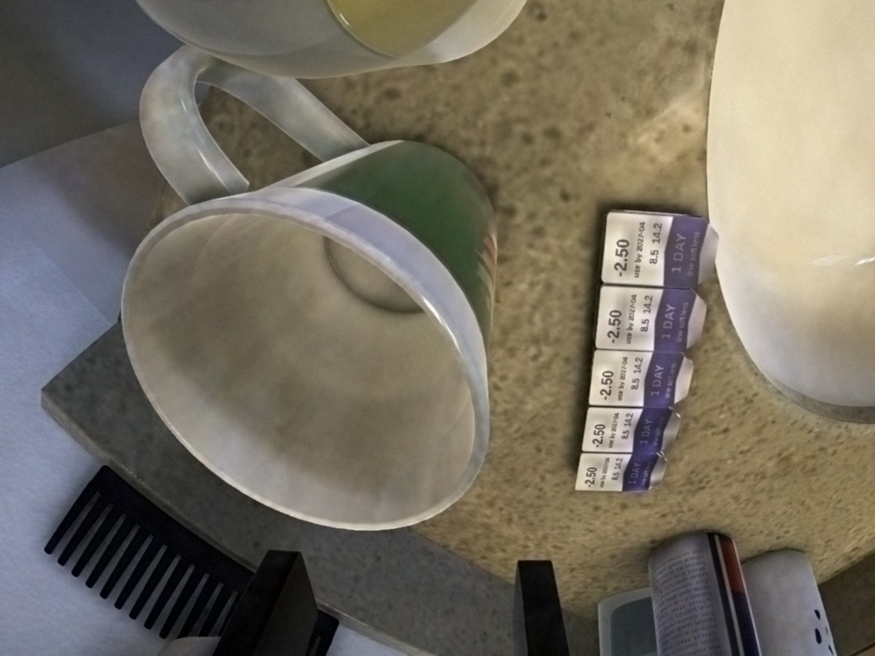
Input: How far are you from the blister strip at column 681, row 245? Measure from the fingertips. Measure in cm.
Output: about 14.6 cm
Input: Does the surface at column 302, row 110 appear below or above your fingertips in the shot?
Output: above
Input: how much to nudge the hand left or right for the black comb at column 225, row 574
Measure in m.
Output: left: 0.113 m
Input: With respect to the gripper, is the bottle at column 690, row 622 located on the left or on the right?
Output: right
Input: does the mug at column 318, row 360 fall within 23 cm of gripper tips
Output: yes
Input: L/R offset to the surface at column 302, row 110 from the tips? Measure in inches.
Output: left: 1.4 in
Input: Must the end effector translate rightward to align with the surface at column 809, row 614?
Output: yes
